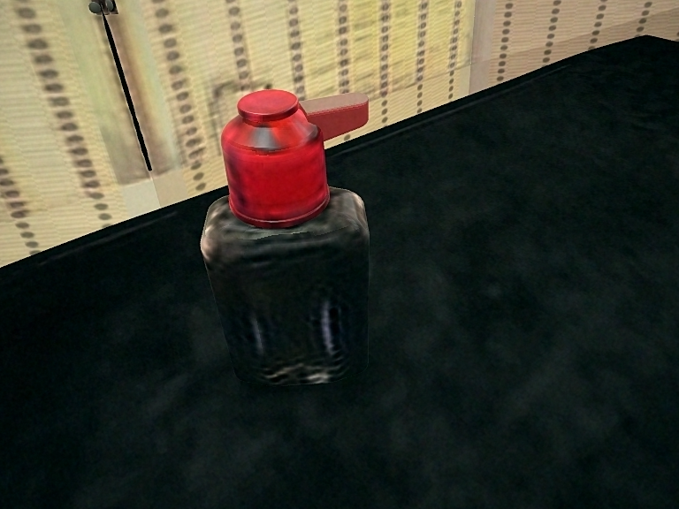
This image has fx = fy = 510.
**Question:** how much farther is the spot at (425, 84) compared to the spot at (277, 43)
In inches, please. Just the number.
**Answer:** 7.8

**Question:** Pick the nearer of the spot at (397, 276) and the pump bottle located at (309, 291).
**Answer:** pump bottle located at (309, 291)

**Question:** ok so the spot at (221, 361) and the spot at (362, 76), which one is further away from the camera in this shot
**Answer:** spot at (362, 76)

